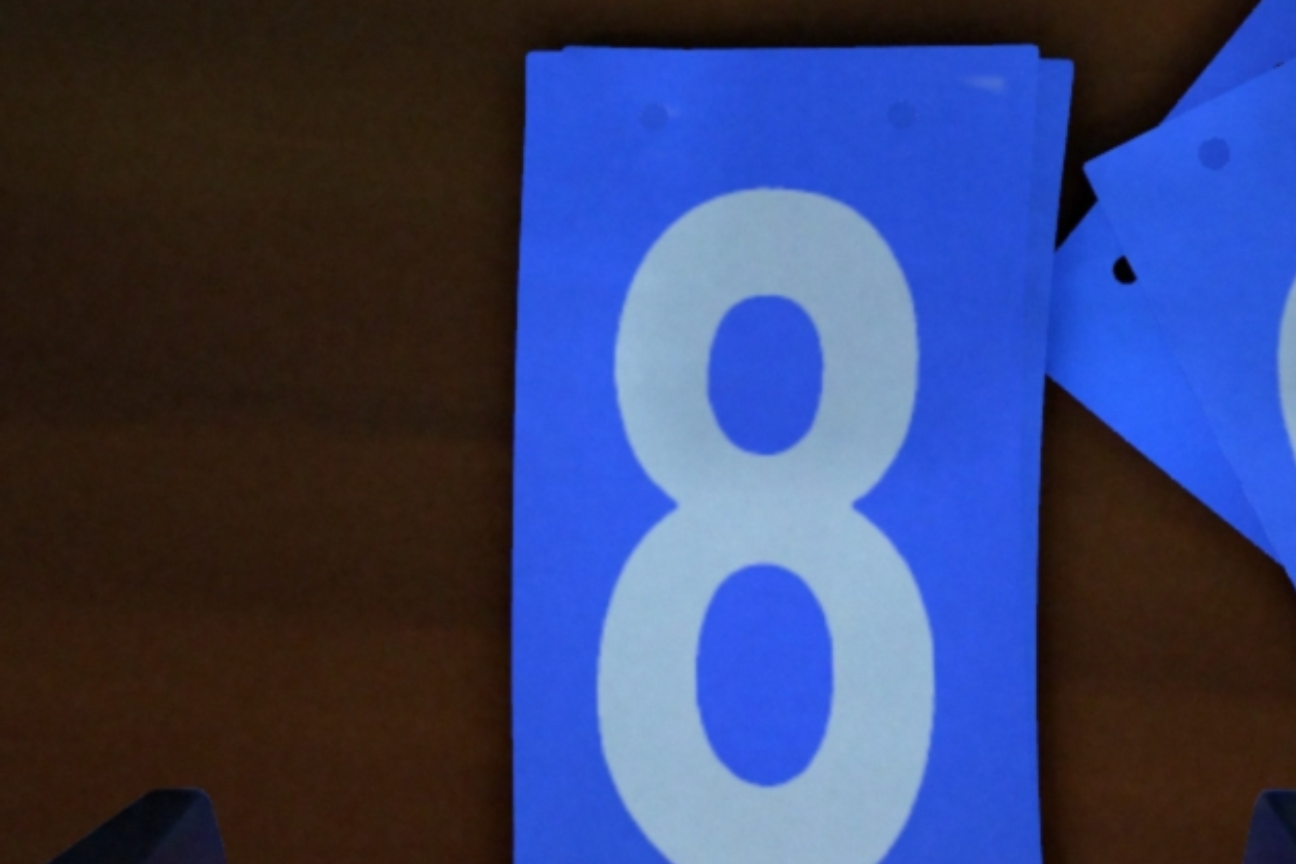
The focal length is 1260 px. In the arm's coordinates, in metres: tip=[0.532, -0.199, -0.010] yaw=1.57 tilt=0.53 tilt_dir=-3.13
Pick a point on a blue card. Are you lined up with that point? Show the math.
Blue card: pixel (786, 516)
Spot straight below the gripper: (765, 689)
Error right in the picture ≈ 0.003 m
Error up in the picture ≈ 0.026 m
Picture right, in the arm's axes = (cos(yaw), sin(yaw)) = (cos(1.57), sin(1.57)) = (0.001, 1.000)
Picture up, in the arm's axes = (-sin(yaw), cos(yaw)) = (-1.000, 0.001)
Move = error right × picture right + error up × picture up = 0.003 × (0.001, 1.000) + 0.026 × (-1.000, 0.001) = (-0.026, 0.003) m
New position = tip + move = (0.532, -0.199) + (-0.026, 0.003) = (0.506, -0.196) m
Distance to move = √((-0.026)² + 0.003²) = 0.026 m
Lined up (within 0.02 m)? 0.026 ≥ 0.02, so no
